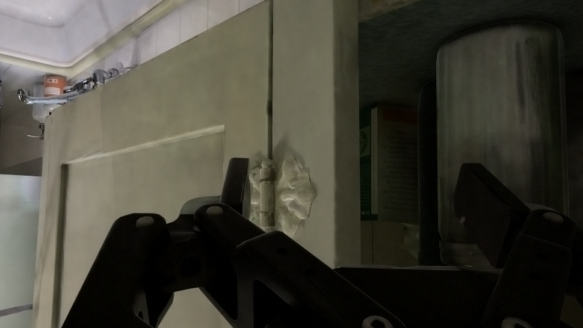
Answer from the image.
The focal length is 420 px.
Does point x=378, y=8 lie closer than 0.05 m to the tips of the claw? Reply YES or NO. NO
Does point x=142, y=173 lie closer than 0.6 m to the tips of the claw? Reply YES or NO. YES
